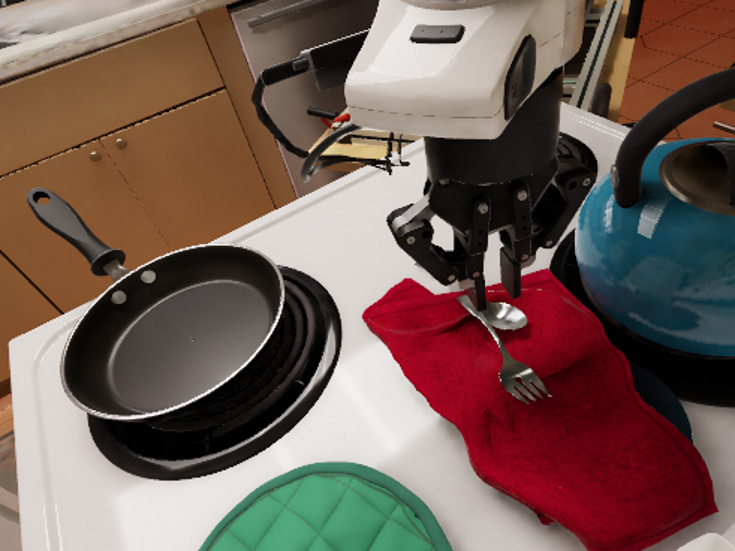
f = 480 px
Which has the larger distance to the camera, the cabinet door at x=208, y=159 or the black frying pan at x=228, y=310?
The cabinet door
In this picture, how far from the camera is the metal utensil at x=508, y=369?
36.7 centimetres
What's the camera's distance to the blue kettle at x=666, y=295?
32.7 centimetres
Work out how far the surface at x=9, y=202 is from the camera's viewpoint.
140.1 centimetres
